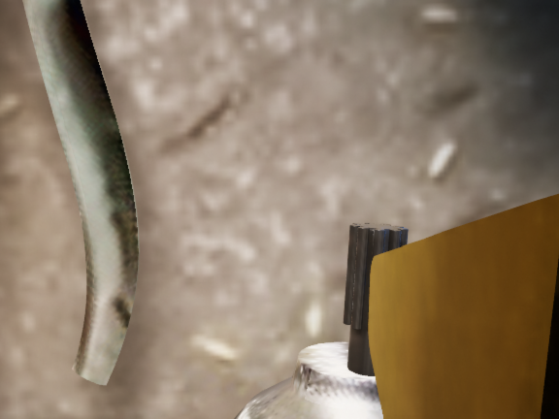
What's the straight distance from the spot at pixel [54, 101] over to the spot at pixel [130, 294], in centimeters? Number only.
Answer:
4.5
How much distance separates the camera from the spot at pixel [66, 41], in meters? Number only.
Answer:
0.129
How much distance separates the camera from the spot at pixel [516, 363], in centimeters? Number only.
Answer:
4.2
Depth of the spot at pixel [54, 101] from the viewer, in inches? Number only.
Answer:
5.3
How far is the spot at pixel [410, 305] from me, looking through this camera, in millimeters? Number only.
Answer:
71
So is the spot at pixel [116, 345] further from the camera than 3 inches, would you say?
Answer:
yes
